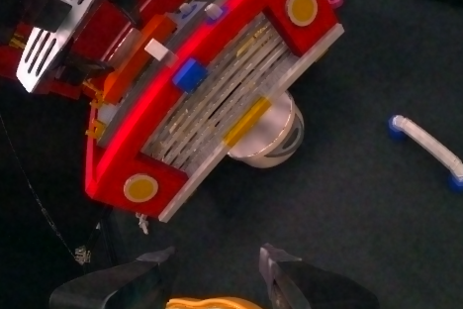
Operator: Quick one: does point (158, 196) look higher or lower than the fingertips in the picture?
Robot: Point (158, 196) is higher in the picture.
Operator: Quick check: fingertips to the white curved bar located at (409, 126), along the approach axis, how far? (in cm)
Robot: I'd say 9 centimetres.
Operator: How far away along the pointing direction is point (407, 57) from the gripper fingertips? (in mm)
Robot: 172 millimetres in the pointing direction.
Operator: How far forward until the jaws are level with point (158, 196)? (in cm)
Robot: That'd be 14 centimetres.
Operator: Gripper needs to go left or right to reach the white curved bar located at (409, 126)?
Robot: Right!
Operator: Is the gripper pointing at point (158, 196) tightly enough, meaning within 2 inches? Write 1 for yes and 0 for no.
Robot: 0
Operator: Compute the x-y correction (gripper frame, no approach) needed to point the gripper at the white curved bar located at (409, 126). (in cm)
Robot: The gripper should go 18 centimetres to the right and 7 centimetres up.
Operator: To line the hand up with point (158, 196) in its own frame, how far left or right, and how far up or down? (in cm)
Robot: The sideways and vertical offset from the gripper's axis to point (158, 196) is 8 centimetres to the left and 2 centimetres down.
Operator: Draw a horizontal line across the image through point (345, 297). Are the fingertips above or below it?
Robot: The fingertips appear above point (345, 297) in the image.
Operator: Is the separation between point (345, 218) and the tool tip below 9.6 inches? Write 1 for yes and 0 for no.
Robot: 1
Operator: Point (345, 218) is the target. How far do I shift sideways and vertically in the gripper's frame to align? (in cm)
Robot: To line the gripper up with point (345, 218) in its own frame, it should move 13 centimetres to the right and 3 centimetres down.
